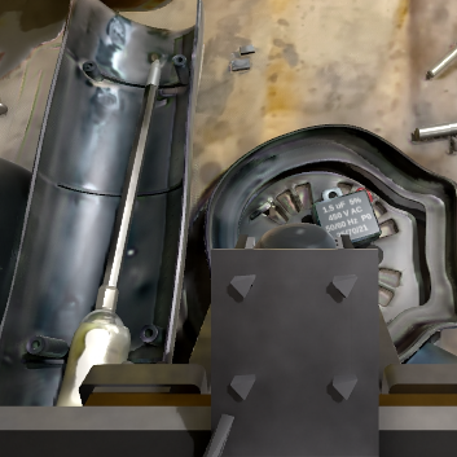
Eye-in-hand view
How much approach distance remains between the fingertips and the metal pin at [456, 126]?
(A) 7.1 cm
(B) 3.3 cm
A
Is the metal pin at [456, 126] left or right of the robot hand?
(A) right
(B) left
A
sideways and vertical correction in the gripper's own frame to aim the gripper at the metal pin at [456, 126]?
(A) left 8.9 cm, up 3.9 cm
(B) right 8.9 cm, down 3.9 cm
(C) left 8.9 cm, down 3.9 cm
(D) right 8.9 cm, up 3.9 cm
D
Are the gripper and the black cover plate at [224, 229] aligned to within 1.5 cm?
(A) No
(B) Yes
A
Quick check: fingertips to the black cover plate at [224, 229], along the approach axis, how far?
2.0 cm.
